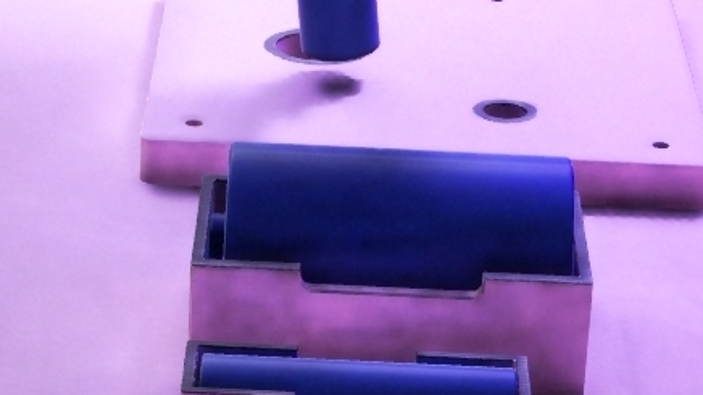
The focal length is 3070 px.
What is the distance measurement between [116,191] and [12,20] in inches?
3.84

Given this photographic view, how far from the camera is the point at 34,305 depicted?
1.751 ft

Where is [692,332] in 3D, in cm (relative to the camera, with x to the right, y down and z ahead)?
(5.9, 2.4, 53.7)

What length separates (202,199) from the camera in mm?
528

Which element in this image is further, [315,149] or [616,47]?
[616,47]

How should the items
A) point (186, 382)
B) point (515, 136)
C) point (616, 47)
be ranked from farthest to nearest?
point (616, 47)
point (515, 136)
point (186, 382)

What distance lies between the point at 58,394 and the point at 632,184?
136mm

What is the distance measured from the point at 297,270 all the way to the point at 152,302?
44 millimetres

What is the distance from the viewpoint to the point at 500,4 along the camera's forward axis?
665 mm

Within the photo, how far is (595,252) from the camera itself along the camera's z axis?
0.567 metres

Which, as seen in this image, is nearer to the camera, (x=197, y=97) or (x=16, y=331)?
(x=16, y=331)

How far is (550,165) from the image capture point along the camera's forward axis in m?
0.516

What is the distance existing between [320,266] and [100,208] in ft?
0.263

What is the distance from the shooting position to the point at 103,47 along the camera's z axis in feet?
2.148

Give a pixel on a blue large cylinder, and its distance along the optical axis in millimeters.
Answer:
[363,213], 507 millimeters

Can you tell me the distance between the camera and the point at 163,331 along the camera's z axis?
527 mm

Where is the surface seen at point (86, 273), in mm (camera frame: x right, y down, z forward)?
(-47, 14, 547)

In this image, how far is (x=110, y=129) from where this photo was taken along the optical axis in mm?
611
